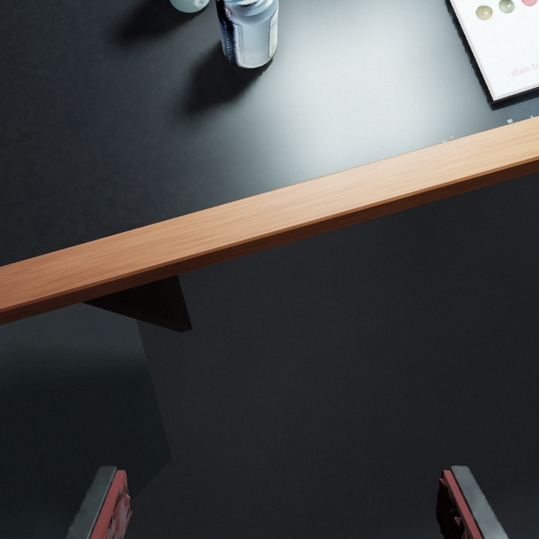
Forward gap along the gripper's axis between gripper tips and the spot at pixel (231, 7) in m?

0.160 m or so.

What's the distance from the claw tips to the spot at pixel (235, 49) in m?

That's about 0.224 m.

on the wrist cam picture how far up or down is the spot at pixel (231, 7) from where the fingers aim
In m, please.

Target offset 0.145 m up.

what correction lines the end effector up with the spot at pixel (483, 55)? horizontal and vertical
In m, please.

0.116 m right and 0.125 m up to line up with the spot at pixel (483, 55).

Sideways move to line up with the spot at pixel (231, 7), please. In m, please.

Should be 0.022 m left.

